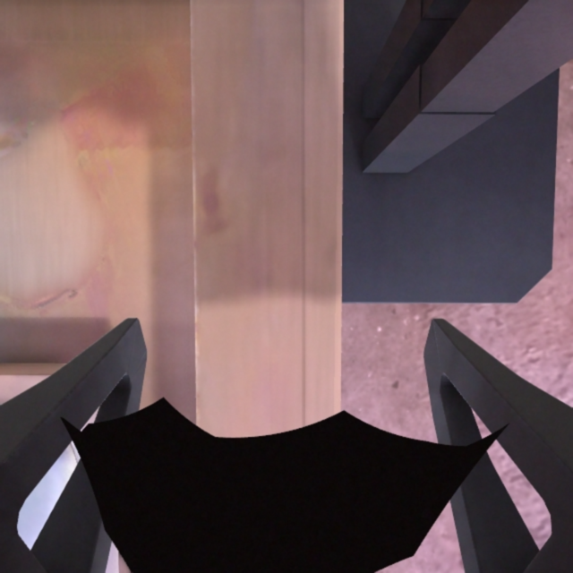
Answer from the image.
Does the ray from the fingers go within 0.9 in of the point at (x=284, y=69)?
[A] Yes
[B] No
[B]
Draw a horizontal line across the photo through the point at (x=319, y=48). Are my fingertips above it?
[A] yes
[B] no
[B]
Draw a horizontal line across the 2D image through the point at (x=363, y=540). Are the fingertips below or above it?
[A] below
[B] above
[B]
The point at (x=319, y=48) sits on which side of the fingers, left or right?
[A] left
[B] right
[B]
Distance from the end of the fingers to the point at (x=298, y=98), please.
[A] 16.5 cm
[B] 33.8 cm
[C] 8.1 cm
[C]
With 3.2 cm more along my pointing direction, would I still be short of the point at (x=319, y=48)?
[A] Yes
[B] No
[A]
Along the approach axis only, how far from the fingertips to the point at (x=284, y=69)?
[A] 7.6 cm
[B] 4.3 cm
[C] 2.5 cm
[A]
